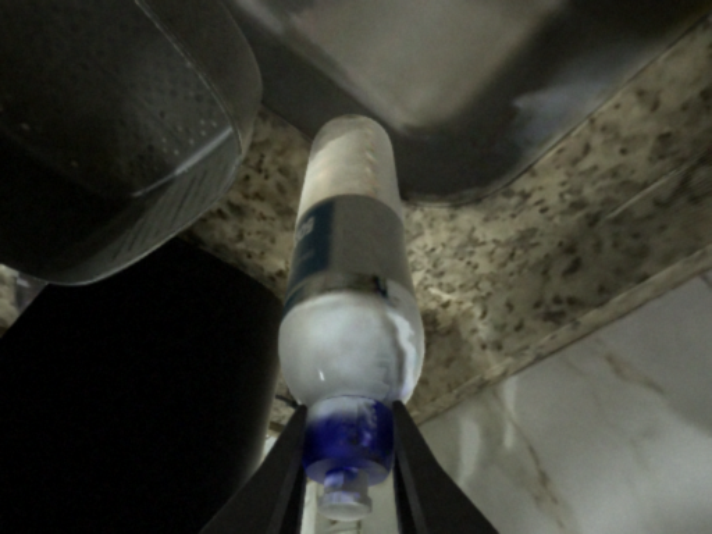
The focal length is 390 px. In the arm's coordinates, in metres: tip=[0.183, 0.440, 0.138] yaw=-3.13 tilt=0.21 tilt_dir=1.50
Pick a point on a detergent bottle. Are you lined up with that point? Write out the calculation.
Detergent bottle: at (342, 207)
Going straight down, the gripper lands at: (357, 160)
Offset right in the image: about -0.005 m
Offset up in the image: about 0.032 m (measured in the arm's xy plane; from this camera angle, the point appears below the landing spot)
Image right, in the arm's axes = (cos(yaw), sin(yaw)) = (cos(-3.13), sin(-3.13)) = (-1.000, -0.012)
Image up, in the arm's axes = (-sin(yaw), cos(yaw)) = (0.012, -1.000)
Move = offset right * image right + offset up * image up = -0.005 * (-1.000, -0.012) + 0.032 * (0.012, -1.000) = (0.005, -0.032) m
Goal = tip + move = (0.183, 0.440) + (0.005, -0.032) = (0.188, 0.408) m
Length of the move = sqrt(0.005^2 + (-0.032)^2) = 0.032 m
Lined up (within 0.02 m)? 0.032 >= 0.02, so no
